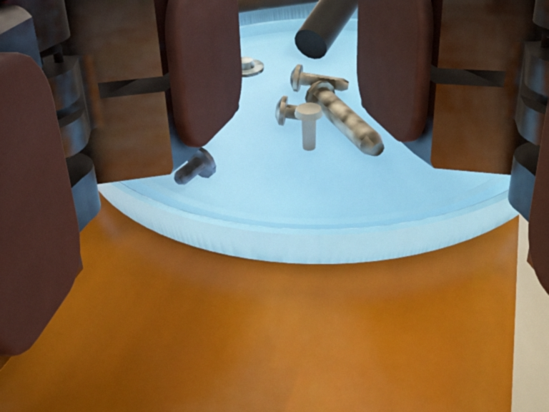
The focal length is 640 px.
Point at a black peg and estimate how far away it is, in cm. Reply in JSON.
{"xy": [313, 28], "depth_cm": 19.1}
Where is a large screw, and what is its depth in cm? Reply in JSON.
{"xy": [344, 113], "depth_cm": 15.7}
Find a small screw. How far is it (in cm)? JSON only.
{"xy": [306, 109], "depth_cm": 14.9}
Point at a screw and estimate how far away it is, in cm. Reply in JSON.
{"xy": [207, 166], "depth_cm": 14.4}
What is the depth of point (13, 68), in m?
0.065
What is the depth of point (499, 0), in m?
0.098
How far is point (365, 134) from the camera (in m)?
0.150
